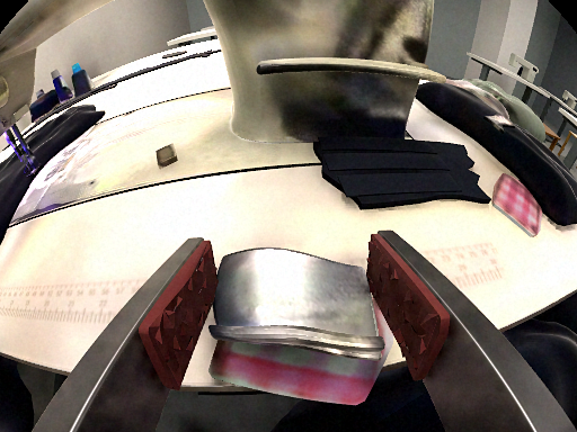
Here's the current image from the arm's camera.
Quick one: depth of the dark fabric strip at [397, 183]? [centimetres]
Close to 12.6 cm.
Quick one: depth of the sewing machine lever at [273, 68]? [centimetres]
Close to 9.6 cm.
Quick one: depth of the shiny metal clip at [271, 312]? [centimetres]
Close to 6.7 cm.
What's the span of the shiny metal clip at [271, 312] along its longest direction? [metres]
It comes to about 0.046 m.
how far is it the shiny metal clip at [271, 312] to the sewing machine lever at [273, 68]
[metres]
Roughly 0.108 m.
